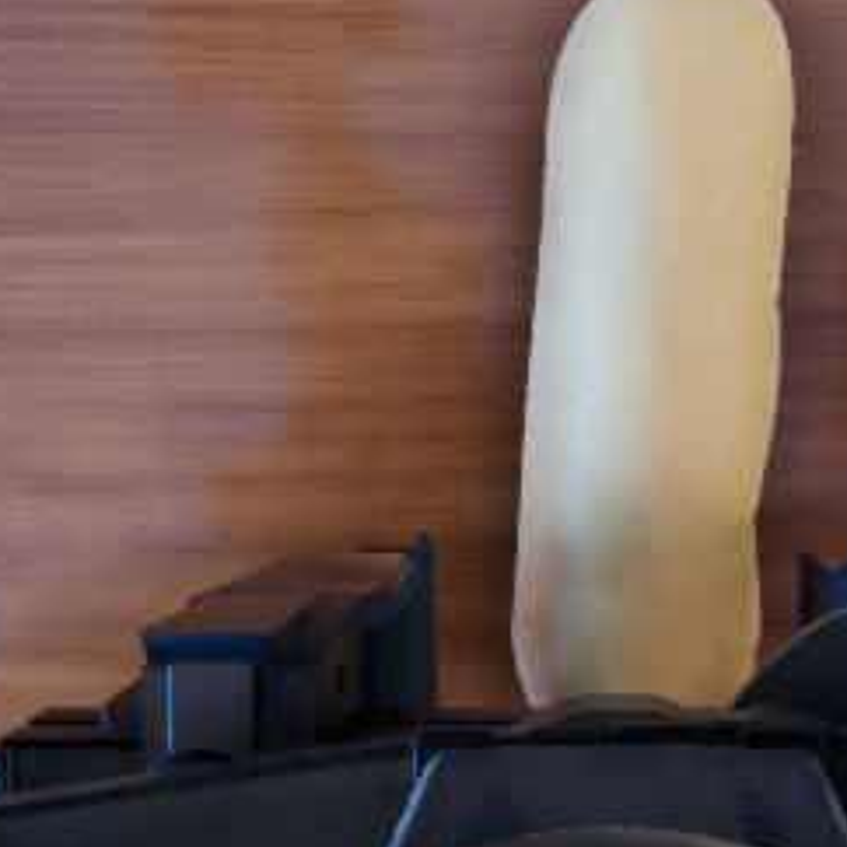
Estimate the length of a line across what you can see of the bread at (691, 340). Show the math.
Physical size ≈ 2.9 cm
Edge pixels: (532, 328), (780, 347)
Size in pixels = √((780 − 532)² + (347 − 328)²) = 249 px
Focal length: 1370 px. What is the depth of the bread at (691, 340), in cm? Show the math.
Distance from the camera = focal length × physical size ÷ size in pixels = 1370 × 2.9 ÷ 249 = 16.0 cm
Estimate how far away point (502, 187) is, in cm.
17.4
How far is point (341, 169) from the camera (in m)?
0.17
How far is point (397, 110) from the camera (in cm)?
17.1
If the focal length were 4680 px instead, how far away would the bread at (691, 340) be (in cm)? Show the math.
Distance from the camera = focal length × physical size ÷ size in pixels = 4680 × 2.9 ÷ 249 = 54.5 cm
